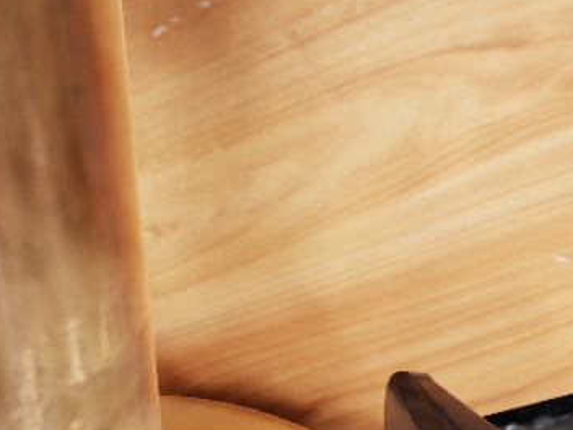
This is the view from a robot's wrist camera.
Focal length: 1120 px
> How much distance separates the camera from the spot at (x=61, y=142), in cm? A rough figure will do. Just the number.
11
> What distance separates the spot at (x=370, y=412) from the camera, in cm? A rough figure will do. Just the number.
26
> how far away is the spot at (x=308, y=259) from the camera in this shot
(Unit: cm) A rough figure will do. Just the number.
23
